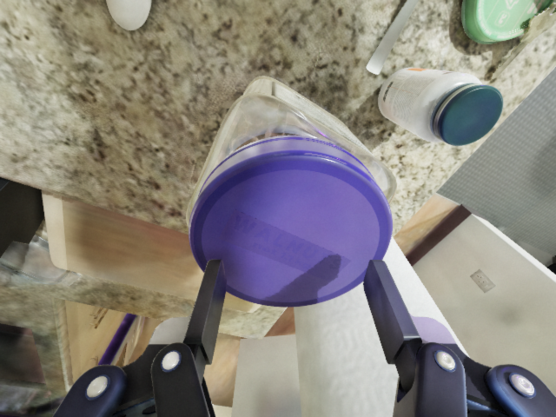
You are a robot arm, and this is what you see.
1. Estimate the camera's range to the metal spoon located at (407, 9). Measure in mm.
About 200 millimetres
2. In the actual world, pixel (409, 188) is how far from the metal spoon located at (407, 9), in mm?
About 192 millimetres
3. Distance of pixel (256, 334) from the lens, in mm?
About 722 millimetres
